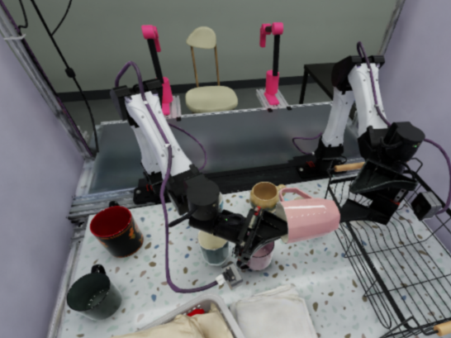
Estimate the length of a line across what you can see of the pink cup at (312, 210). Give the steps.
Physical size ≈ 12.0 cm
Edges: (278, 217), (336, 206)
Size in the image = √((336 − 278)² + (217 − 206)²) = 59 px
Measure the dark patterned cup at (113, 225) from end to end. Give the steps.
Physical size ≈ 15.0 cm
Edges: (100, 211), (137, 251)
Size in the image = √((137 − 100)² + (251 − 211)²) = 54 px
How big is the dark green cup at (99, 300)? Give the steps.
Physical size ≈ 11.9 cm
Edges: (78, 278), (112, 314)
Size in the image = √((112 − 78)² + (314 − 278)²) = 50 px
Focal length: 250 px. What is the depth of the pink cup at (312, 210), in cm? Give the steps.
Depth = focal length × physical size ÷ size in the image = 250 × 12.0 ÷ 59 = 50.8 cm
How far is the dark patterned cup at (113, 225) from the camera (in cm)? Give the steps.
Depth = focal length × physical size ÷ size in the image = 250 × 15.0 ÷ 54 = 69.4 cm
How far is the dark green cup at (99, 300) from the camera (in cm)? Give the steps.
Depth = focal length × physical size ÷ size in the image = 250 × 11.9 ÷ 50 = 59.5 cm
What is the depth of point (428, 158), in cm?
86.4
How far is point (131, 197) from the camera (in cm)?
88.0
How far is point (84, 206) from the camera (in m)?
0.855
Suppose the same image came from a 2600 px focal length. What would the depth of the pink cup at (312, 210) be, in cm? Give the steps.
Depth = focal length × physical size ÷ size in the image = 2600 × 12.0 ÷ 59 = 528.8 cm
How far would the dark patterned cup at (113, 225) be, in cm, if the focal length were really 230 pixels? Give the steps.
Depth = focal length × physical size ÷ size in the image = 230 × 15.0 ÷ 54 = 63.9 cm
